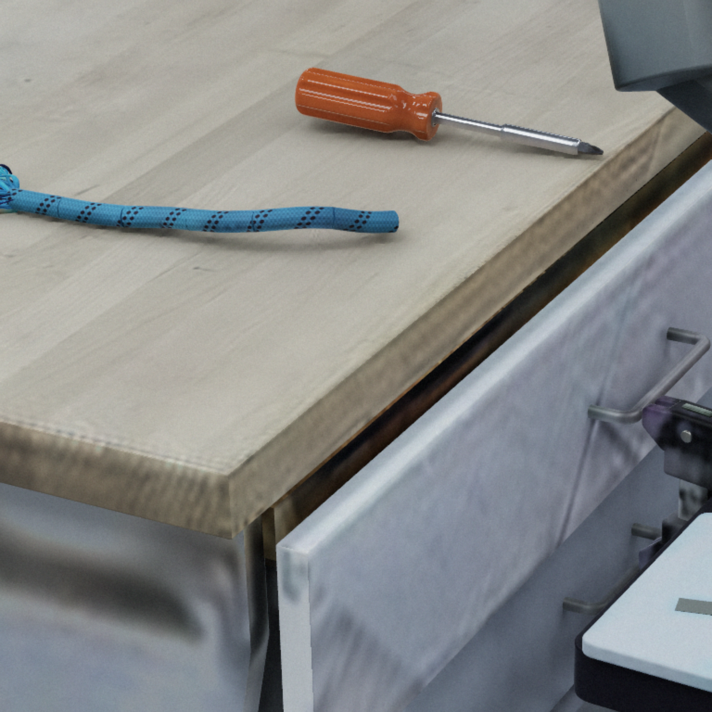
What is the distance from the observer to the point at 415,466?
1.417 meters

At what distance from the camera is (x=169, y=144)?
166.9 cm

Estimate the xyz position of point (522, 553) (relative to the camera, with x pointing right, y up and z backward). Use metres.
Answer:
(0.092, -0.110, -1.562)

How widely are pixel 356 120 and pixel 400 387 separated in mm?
278

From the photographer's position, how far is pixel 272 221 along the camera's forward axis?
150.8 centimetres

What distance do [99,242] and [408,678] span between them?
0.969 ft

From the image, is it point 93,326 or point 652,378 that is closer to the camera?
point 93,326

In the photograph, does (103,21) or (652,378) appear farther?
(103,21)

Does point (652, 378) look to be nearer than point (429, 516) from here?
No

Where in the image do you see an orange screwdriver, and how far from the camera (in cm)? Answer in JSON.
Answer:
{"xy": [375, 109], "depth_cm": 165.3}

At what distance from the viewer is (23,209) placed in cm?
157.5

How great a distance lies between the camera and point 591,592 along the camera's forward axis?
1.724 meters

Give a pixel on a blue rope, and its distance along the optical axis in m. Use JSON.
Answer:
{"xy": [301, 215], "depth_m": 1.505}

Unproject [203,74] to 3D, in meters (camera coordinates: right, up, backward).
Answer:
(-0.096, 0.178, -1.776)

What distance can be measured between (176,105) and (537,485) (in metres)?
0.351

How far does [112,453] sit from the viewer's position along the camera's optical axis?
1321 millimetres

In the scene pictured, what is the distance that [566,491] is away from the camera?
160.3 centimetres

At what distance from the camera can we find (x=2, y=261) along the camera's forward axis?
1.519 m

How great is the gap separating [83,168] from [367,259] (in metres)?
0.219
